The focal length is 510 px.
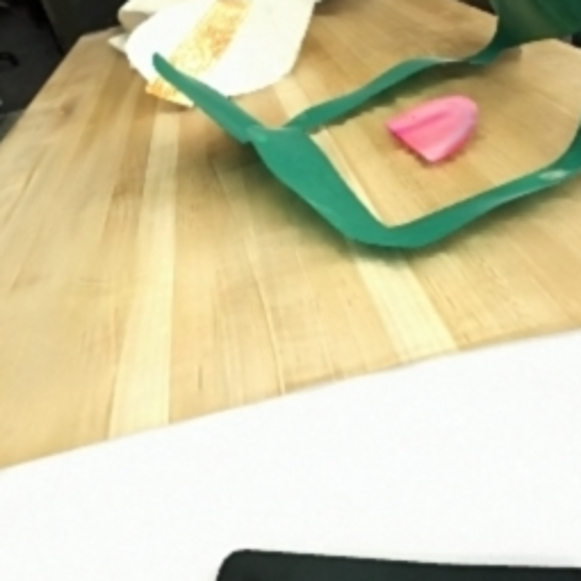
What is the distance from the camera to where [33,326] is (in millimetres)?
300

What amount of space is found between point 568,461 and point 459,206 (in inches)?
6.50

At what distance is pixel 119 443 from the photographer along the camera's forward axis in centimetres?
20.6

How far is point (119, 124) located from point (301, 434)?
0.438 metres

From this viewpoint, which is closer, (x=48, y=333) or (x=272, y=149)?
(x=48, y=333)

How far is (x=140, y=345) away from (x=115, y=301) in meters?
0.044

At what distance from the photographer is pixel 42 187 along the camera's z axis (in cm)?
43.7

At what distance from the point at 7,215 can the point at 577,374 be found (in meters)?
0.411

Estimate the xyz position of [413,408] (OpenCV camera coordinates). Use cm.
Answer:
(4.6, 4.2, 19.8)

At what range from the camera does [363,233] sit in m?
0.287

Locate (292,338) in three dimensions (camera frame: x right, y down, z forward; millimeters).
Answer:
(1, 21, 254)

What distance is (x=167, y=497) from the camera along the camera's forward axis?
0.617ft

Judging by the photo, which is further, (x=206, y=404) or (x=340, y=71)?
(x=340, y=71)

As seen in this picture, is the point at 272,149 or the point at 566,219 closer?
the point at 566,219

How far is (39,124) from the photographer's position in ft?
1.864

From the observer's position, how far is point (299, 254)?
0.301 m

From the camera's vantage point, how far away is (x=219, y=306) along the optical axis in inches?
11.07
